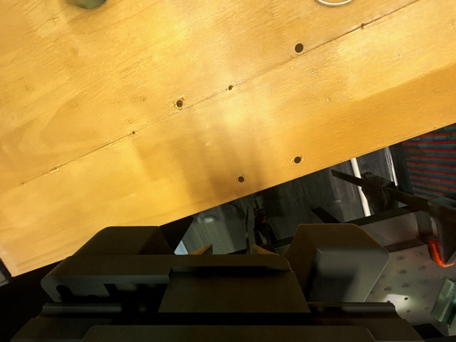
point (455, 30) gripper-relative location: right: 24.1 cm, up: 20.9 cm, forward: 9.9 cm
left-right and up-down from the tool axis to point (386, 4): right: 16.7 cm, up: 23.5 cm
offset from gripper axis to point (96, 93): left: 18.4 cm, up: 15.1 cm
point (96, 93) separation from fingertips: 26.3 cm
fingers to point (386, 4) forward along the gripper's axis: 10.9 cm
